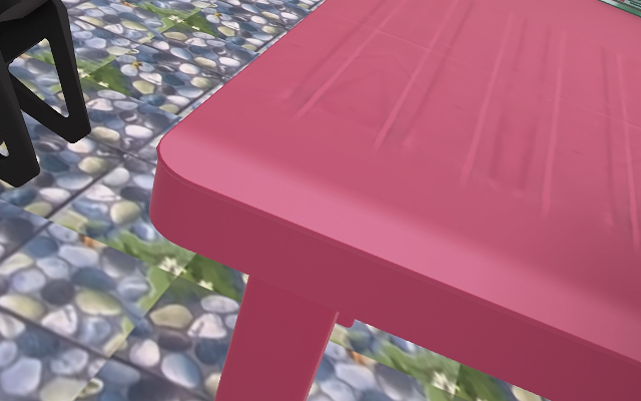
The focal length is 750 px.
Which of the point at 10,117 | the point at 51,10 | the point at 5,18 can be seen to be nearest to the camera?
the point at 10,117

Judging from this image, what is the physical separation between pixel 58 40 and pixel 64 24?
0.011 m

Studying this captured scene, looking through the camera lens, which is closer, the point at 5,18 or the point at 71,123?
the point at 5,18

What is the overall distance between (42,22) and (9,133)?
10.9 cm

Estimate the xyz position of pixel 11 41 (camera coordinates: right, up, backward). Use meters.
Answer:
(-0.179, 0.092, -0.432)

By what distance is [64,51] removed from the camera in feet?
1.420

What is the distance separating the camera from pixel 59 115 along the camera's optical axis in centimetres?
44.4

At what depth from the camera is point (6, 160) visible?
1.157ft

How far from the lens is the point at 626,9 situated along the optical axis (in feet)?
2.274

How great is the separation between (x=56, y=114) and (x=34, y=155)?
94 mm

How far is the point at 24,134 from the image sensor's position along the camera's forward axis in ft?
1.146

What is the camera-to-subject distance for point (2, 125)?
0.345 meters

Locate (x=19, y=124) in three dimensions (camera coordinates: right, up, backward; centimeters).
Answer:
(-14.0, 3.5, -34.7)

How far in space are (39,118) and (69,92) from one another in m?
0.025

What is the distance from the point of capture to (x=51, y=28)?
1.409ft

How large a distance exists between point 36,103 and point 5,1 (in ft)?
0.257

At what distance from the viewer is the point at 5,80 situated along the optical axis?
0.339 meters

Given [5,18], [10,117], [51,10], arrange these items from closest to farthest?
[10,117] → [5,18] → [51,10]

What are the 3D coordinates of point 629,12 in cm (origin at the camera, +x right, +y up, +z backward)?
(28.6, 17.4, -69.0)

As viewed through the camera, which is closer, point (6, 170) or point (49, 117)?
point (6, 170)

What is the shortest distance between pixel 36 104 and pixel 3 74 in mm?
105

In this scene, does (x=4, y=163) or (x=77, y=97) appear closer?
(x=4, y=163)

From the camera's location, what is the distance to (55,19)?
42.8 cm
